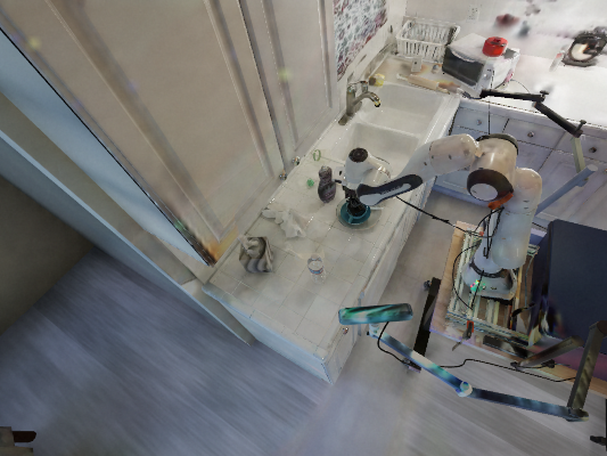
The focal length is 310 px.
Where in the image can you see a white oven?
(473, 66)

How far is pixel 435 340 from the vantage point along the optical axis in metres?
2.009

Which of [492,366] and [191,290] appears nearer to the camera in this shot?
[191,290]

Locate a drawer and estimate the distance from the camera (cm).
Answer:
(473, 120), 198.3 cm

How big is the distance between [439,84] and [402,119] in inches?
11.89

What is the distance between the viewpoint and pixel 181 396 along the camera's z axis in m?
2.056

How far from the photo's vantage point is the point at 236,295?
1388 millimetres

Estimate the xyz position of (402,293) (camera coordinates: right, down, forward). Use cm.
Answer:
(71.3, 46.9, 221.3)

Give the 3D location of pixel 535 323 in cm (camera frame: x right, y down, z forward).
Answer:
(89.5, 36.6, 116.5)

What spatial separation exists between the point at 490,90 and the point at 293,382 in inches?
77.02

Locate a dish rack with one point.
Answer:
[425,45]

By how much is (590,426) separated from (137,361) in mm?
2784

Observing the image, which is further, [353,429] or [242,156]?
[353,429]

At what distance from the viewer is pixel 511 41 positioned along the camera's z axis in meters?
2.060

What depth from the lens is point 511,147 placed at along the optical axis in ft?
2.807

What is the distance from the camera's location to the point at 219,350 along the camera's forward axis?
2182mm

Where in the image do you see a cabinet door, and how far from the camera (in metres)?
(309, 107), 1.024 metres

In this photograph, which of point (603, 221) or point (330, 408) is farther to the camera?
point (603, 221)

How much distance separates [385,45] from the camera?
219.3cm

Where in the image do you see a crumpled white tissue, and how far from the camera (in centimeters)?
(273, 208), 160.2 centimeters

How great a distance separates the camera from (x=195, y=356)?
7.169 feet

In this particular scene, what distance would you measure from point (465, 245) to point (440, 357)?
895mm
